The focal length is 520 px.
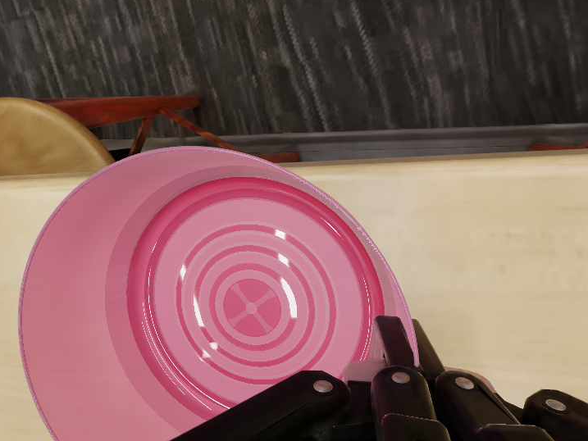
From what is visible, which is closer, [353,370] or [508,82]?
[353,370]

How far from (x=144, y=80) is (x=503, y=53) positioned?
82.9 cm

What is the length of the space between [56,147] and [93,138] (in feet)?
0.15

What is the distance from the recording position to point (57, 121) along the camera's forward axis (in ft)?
2.03

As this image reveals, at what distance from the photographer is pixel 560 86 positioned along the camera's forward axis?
3.416ft

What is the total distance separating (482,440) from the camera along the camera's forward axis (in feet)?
0.31

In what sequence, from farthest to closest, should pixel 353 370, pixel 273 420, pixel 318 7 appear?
pixel 318 7, pixel 353 370, pixel 273 420

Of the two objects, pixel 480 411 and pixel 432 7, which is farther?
pixel 432 7

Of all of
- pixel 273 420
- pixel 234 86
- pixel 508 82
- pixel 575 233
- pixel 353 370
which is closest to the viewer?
pixel 273 420

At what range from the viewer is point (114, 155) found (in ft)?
4.08

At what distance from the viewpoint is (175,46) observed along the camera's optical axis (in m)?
1.25

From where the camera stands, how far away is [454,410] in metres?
0.11

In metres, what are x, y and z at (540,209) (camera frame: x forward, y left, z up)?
(0.202, -0.096, 0.004)

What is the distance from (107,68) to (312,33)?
53.3cm

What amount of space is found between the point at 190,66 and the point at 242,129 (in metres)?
0.20

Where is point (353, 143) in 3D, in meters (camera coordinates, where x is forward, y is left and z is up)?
(1.176, -0.135, 0.173)

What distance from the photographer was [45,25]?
4.386ft

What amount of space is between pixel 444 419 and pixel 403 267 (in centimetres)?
10.8

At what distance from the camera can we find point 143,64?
128.3 cm

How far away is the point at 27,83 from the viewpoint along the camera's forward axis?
1.39 m

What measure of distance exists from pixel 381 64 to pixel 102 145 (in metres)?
0.70

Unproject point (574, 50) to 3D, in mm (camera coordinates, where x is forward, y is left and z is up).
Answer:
(1022, -552, 335)
